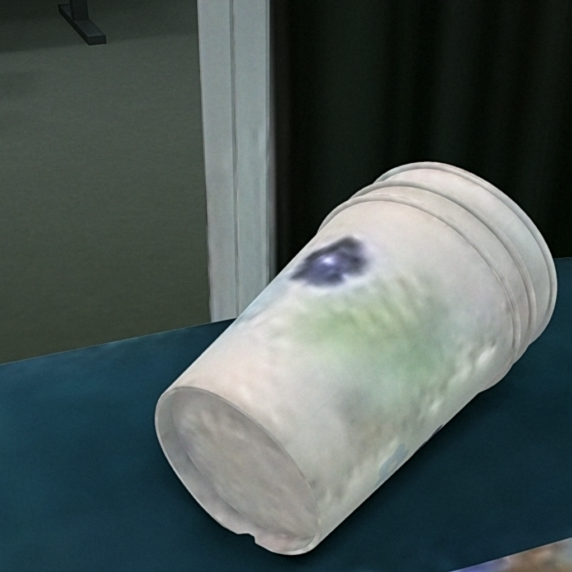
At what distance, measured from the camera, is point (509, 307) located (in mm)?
253

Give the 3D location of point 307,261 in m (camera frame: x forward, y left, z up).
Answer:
(0.248, -0.006, 0.006)

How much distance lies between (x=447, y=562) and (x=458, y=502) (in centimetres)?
2.2

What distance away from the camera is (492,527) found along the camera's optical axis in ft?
0.80

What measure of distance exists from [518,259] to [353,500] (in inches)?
3.25

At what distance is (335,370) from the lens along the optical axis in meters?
0.22

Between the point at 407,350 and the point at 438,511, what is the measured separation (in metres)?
0.05

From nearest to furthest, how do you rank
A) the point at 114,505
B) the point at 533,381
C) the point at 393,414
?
1. the point at 393,414
2. the point at 114,505
3. the point at 533,381

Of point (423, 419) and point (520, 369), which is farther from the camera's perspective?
point (520, 369)

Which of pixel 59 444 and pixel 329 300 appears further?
pixel 59 444

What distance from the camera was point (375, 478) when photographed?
0.739ft

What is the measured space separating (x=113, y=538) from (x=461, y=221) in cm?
12.4

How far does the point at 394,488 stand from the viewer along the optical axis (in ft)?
0.84

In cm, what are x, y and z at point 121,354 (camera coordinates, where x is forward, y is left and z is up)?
(31.8, 5.6, -2.3)

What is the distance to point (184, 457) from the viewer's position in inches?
9.71

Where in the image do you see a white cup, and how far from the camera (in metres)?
(318, 392), 0.214 metres

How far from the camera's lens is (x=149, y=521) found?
0.806 ft

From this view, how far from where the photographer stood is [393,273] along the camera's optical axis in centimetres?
23.8
